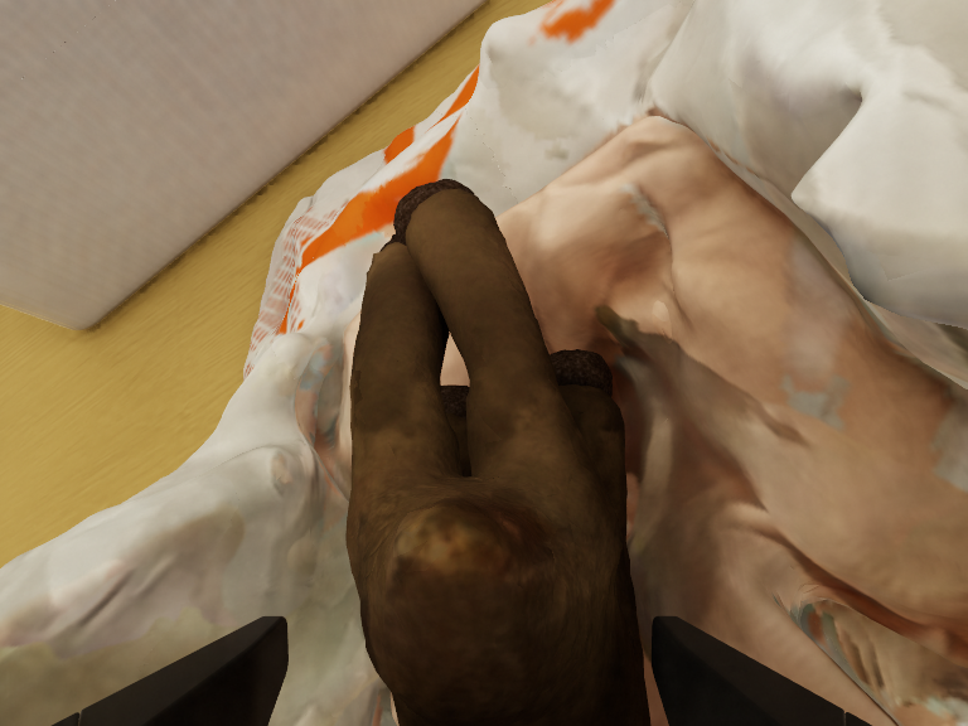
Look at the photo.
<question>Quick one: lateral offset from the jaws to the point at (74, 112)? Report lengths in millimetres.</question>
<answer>180 millimetres to the left</answer>
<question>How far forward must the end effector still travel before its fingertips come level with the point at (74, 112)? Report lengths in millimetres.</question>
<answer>155 millimetres</answer>
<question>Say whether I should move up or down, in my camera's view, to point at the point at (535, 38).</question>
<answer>up</answer>
